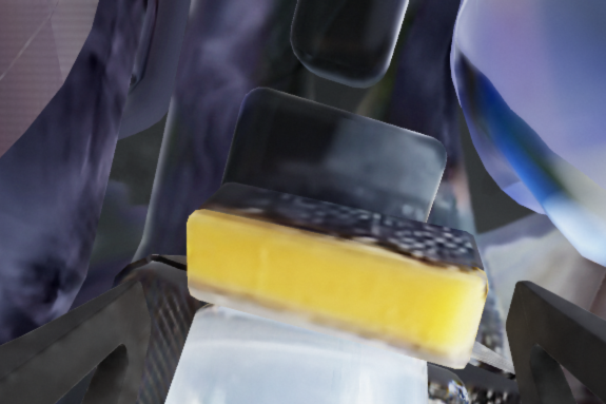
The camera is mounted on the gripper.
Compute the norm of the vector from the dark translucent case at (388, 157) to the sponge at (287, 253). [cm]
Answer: 4.2
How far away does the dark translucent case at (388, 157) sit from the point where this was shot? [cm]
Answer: 14.2
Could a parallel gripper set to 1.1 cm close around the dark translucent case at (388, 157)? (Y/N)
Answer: N
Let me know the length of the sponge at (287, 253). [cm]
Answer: 7.2
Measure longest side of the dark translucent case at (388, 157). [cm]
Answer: 5.9
